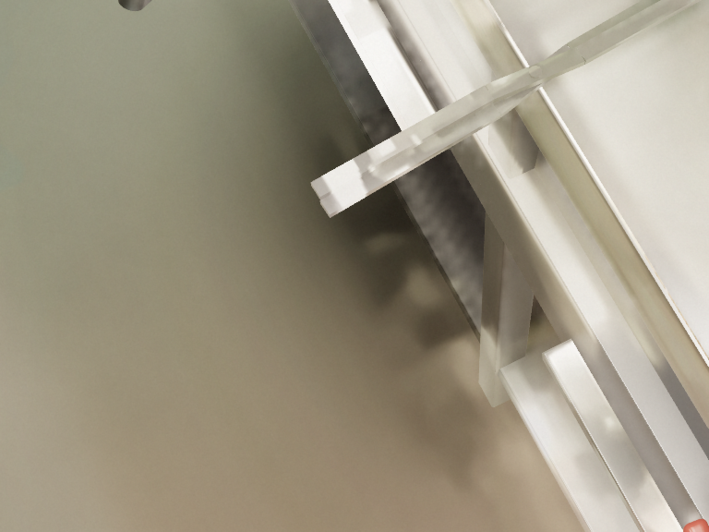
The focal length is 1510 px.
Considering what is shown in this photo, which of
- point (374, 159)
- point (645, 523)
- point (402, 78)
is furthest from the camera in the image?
point (402, 78)

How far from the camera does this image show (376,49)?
1.297 meters

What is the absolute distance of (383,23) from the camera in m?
1.306

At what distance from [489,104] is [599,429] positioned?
371 mm

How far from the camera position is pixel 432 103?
127.4 cm

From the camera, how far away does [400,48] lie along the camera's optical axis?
1296mm

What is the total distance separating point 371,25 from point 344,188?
453 millimetres

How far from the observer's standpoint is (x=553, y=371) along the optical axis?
1.193 metres

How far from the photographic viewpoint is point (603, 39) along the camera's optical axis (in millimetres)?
904

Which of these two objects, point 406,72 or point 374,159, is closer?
point 374,159

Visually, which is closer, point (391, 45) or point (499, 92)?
point (499, 92)

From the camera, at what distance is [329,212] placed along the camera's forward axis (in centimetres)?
87.9

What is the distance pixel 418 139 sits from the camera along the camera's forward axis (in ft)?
2.903

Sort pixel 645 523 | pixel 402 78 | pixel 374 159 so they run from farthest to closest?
pixel 402 78
pixel 645 523
pixel 374 159

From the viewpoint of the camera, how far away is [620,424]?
117.3 centimetres

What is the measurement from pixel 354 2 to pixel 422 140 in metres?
0.459

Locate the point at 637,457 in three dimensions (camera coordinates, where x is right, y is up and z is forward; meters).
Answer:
(0.218, -0.148, 1.162)

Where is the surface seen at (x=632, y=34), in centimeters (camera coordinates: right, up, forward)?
(16.7, 13.9, 90.5)

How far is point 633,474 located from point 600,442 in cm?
3.5

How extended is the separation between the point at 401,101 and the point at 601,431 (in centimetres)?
32.7

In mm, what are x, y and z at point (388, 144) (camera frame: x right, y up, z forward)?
(20, 71, 885)

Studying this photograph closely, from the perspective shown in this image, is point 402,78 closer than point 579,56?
No

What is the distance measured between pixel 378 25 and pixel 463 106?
1.418 feet
